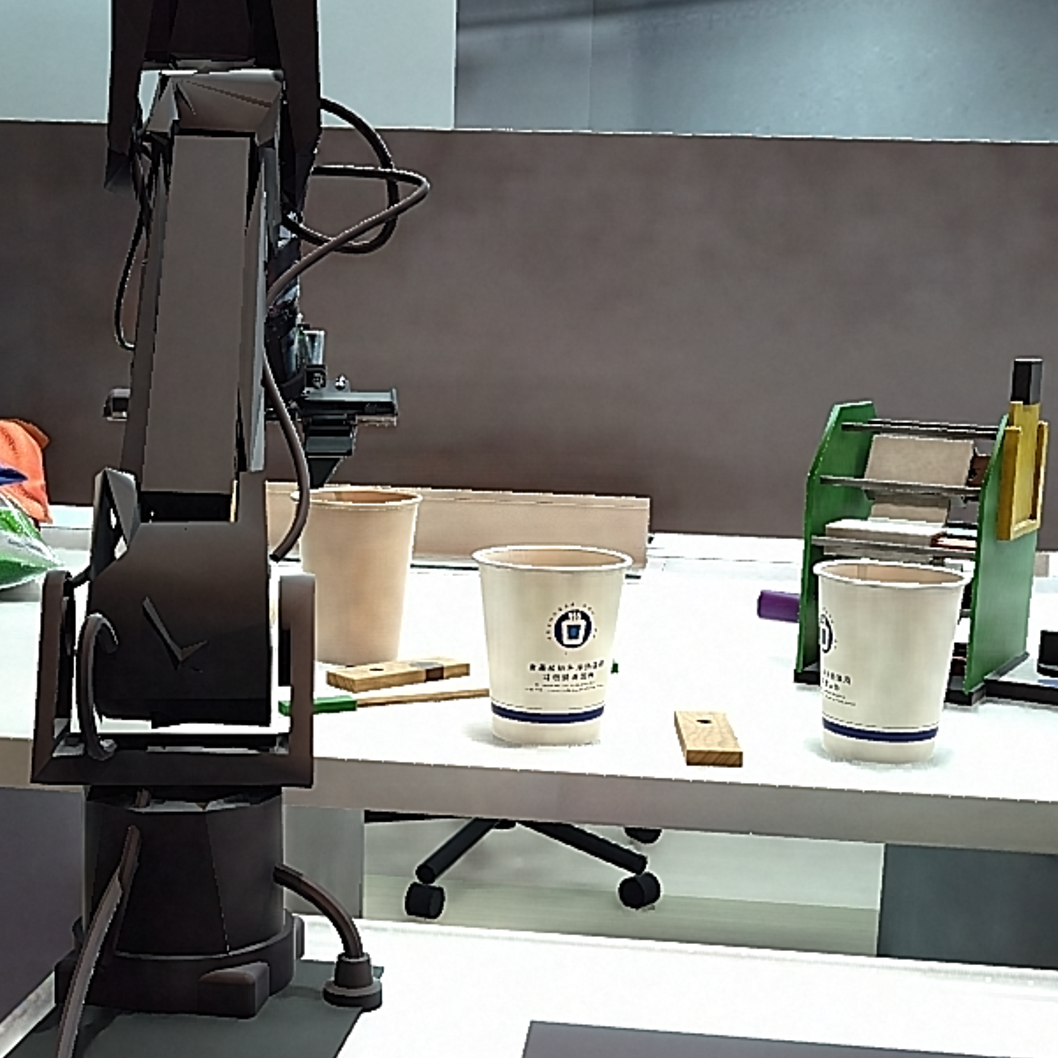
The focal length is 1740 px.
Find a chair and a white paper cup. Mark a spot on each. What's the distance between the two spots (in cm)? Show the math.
Chair: pixel (423, 895), depth ≈ 271.7 cm
White paper cup: pixel (525, 611), depth ≈ 80.5 cm
Gap across the image ≈ 44.1 cm
Depth gap = 271.7 − 80.5 = 191.2 cm
Distance = √(gap across the image² + depth gap²) = √(44.1² + 191.2²) = 196.2 cm
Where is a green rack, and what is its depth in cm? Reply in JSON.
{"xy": [891, 513], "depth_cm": 100.4}
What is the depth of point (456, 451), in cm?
145.6
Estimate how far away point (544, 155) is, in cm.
140.1
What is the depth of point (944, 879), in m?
1.67
